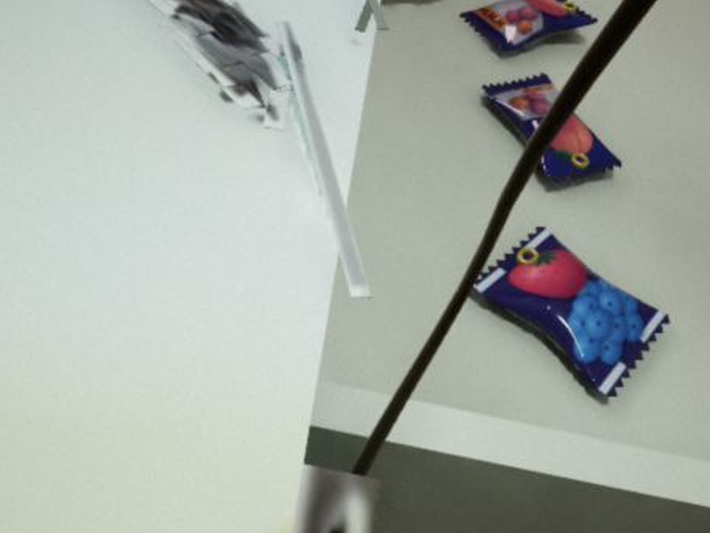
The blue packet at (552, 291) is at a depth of 24.3 centimeters.
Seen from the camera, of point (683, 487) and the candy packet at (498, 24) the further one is the candy packet at (498, 24).
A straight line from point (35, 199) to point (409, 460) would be 8.4 centimeters long.
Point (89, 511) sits 9.5 centimeters from the camera.
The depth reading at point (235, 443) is 10.5 centimeters.
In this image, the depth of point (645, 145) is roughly 32.3 centimeters.
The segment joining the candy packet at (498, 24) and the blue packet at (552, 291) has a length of 15.7 centimeters.
